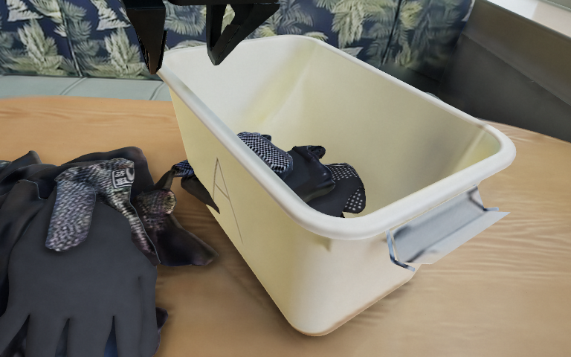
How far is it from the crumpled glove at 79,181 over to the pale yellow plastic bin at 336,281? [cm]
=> ~23.3 centimetres
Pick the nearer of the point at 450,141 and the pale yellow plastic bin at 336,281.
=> The pale yellow plastic bin at 336,281
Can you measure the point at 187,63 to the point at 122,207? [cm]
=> ~15.4 centimetres
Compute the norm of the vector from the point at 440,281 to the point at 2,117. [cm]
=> ~60.9 centimetres
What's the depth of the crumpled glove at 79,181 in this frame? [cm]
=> ~30.2 centimetres
